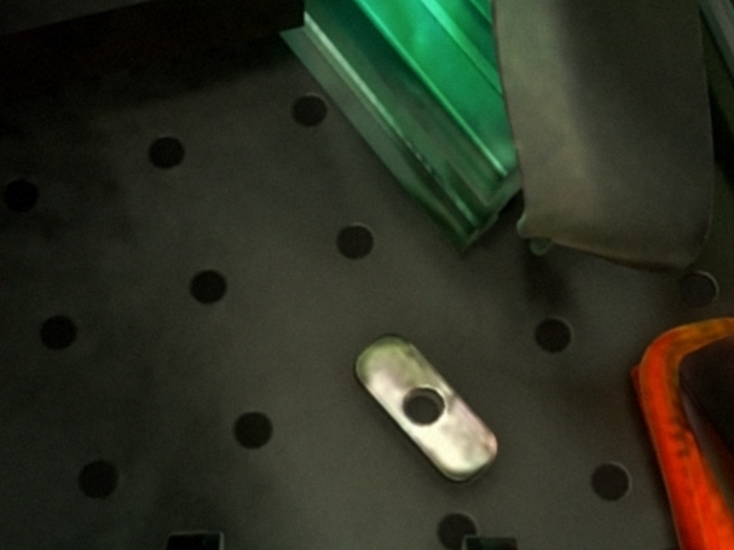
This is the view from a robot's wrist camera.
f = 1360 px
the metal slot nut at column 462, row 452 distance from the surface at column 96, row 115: 3.4 inches
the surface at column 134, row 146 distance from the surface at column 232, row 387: 1.8 inches
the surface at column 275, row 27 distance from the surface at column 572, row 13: 3.4 inches
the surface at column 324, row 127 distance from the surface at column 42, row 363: 2.5 inches
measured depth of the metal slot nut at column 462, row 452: 8.3 inches
